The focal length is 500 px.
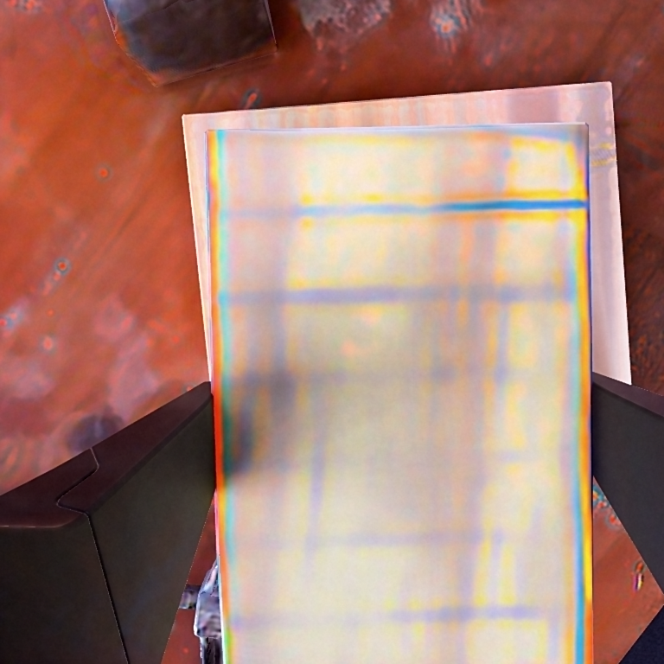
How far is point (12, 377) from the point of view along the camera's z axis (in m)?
0.181

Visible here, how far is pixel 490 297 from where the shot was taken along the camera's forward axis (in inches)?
3.82

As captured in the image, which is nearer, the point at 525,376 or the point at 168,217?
the point at 525,376

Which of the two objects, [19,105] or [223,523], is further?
[19,105]

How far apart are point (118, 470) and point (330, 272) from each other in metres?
0.051

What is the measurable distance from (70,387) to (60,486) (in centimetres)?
13.2

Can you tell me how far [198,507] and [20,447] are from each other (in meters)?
0.129

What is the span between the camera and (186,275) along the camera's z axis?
0.179 meters

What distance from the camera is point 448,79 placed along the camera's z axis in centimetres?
17.6

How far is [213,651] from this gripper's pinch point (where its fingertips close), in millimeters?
119

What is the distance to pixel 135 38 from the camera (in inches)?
5.66

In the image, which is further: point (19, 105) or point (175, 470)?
point (19, 105)

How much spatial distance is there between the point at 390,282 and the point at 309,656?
7.6 centimetres

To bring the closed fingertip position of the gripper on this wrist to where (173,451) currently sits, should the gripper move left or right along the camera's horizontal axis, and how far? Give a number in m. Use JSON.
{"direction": "left", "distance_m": 0.037}

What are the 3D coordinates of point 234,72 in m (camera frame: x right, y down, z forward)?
(-0.034, -0.091, 0.176)

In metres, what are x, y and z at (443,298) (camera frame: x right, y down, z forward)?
(0.022, -0.006, 0.097)

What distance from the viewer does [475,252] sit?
0.097 m

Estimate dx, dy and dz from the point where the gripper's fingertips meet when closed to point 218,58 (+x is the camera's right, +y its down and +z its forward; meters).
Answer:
(-0.049, -0.105, 0.056)

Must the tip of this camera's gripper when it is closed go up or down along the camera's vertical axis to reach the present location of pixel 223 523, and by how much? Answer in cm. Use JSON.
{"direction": "down", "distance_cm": 2.3}

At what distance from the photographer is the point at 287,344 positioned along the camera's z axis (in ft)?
0.320

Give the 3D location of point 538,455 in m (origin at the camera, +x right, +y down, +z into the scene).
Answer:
(0.040, 0.024, 0.098)

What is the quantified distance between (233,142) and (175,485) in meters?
0.063

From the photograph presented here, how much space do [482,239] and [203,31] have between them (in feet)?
0.366

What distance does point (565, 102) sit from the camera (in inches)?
6.18

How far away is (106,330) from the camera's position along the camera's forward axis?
180 millimetres

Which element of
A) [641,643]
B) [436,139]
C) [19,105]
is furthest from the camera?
[641,643]

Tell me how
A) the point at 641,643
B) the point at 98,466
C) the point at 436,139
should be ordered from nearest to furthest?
the point at 98,466
the point at 436,139
the point at 641,643
